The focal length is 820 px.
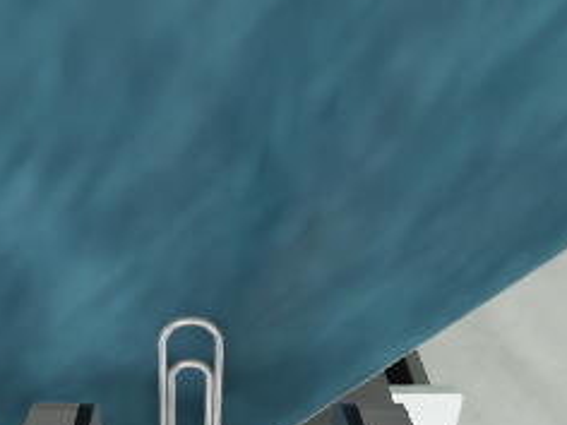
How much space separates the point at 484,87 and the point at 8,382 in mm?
63

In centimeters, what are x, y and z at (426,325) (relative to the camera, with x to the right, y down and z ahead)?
(1.6, 1.3, 9.8)

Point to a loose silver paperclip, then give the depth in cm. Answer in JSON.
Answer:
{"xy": [164, 411], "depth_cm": 9.8}

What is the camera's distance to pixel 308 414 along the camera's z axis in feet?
0.339

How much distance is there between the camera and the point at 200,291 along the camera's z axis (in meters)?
0.092

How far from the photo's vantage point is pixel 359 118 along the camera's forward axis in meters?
0.084

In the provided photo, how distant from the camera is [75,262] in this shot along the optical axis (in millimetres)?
88

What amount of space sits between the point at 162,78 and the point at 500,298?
3.258ft

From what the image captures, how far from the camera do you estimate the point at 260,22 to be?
78mm

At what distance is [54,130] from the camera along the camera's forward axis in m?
0.081

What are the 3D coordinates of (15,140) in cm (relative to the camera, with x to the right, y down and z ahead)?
(-2.7, -0.7, 8.1)

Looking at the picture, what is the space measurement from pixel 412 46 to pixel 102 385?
2.05 inches

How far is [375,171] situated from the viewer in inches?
3.43

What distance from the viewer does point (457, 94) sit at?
0.276 feet
